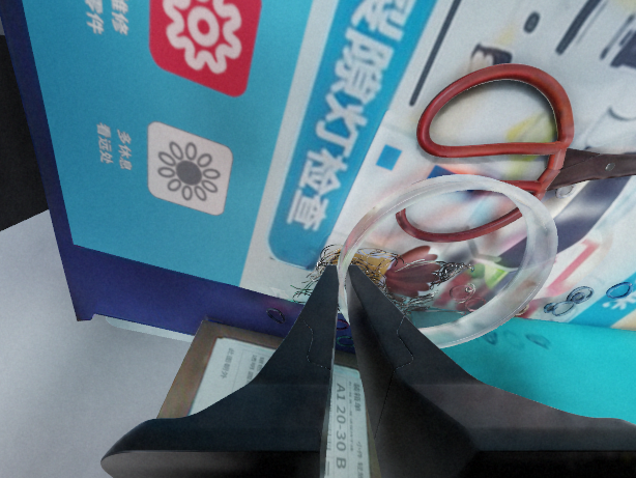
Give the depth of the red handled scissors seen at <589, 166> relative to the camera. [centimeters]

13.9 centimeters

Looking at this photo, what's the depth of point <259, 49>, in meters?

0.117 meters

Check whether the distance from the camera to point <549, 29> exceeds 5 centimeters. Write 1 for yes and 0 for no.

1

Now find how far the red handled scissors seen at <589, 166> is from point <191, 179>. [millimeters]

233 millimeters

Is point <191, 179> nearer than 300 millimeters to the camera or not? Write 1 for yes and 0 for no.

1

